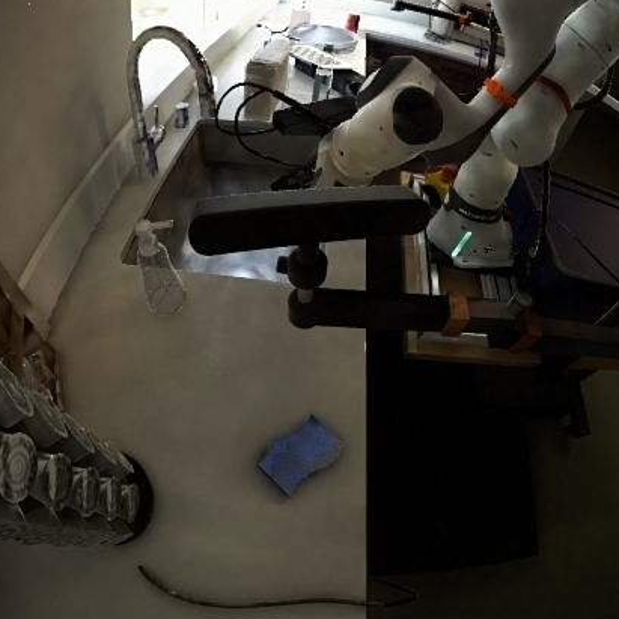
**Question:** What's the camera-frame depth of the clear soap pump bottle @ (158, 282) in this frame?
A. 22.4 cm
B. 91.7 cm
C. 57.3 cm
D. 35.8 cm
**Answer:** C

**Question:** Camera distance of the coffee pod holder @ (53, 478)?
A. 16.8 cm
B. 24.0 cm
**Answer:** B

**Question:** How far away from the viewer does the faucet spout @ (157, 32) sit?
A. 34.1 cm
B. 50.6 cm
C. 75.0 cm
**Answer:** B

